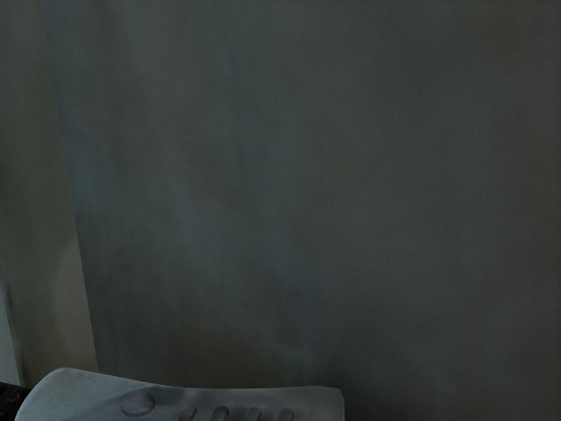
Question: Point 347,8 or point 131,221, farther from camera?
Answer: point 131,221

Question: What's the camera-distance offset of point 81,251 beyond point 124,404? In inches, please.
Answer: roughly 4.8 in

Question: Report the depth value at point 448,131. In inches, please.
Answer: roughly 19.1 in

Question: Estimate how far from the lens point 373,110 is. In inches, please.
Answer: roughly 19.8 in

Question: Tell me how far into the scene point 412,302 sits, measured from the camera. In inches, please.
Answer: roughly 21.1 in

